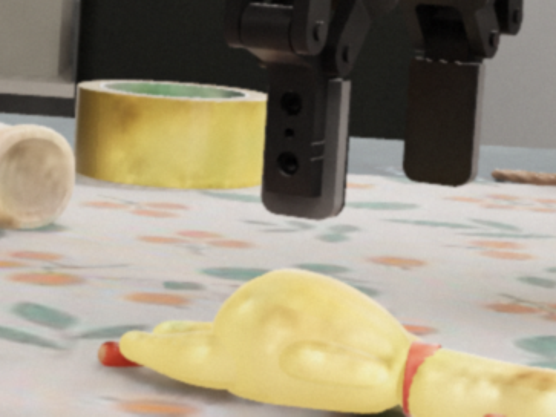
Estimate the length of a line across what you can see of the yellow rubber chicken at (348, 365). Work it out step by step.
Real size: about 3.5 cm
Edges: (343, 412), (357, 289)
Size in the image = sqrt((357 - 343)^2 + (412 - 289)^2) = 124 px
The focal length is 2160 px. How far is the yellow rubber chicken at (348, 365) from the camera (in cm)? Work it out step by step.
Depth = focal length * real size / size in the image = 2160 * 3.5 / 124 = 61.0 cm
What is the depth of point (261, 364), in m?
0.609
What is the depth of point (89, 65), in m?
2.118
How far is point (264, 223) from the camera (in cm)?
96.7
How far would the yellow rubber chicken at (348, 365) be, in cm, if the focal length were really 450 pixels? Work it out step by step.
Depth = focal length * real size / size in the image = 450 * 3.5 / 124 = 12.7 cm
